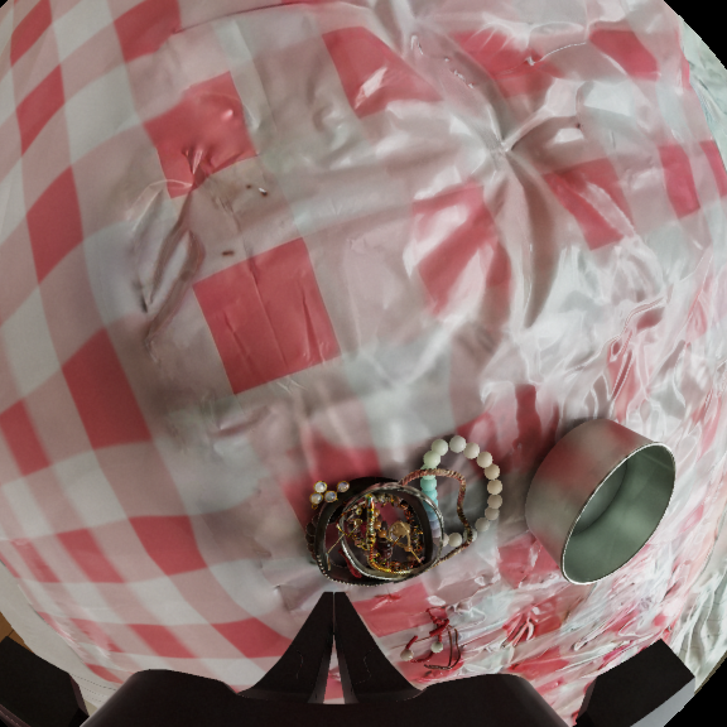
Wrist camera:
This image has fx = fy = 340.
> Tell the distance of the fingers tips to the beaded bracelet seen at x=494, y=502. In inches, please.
4.4 in
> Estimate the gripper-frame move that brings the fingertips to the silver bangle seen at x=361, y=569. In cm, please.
right by 1.6 cm; down by 3.2 cm; forward by 5.4 cm
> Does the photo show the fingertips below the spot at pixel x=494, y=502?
yes
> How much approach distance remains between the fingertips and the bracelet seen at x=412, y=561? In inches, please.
2.5 in
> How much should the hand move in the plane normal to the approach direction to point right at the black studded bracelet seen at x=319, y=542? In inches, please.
left by 0.3 in; down by 0.5 in
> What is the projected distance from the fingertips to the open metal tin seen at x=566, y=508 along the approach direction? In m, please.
0.029 m
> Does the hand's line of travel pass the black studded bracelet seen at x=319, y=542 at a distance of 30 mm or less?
yes
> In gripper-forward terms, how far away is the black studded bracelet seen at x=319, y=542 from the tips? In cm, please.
5.7 cm
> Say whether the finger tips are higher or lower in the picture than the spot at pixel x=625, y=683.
higher
